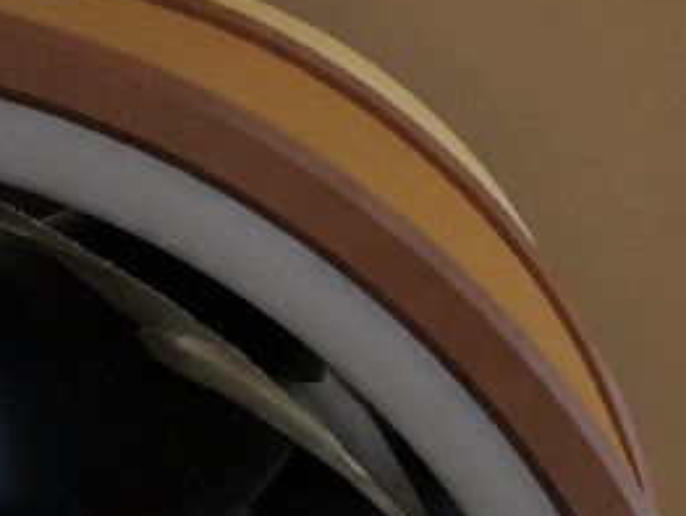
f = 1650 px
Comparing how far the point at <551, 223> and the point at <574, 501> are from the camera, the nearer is the point at <574, 501>.
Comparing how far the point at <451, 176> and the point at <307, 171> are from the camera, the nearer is the point at <307, 171>.
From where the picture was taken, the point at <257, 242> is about 0.08 m away.
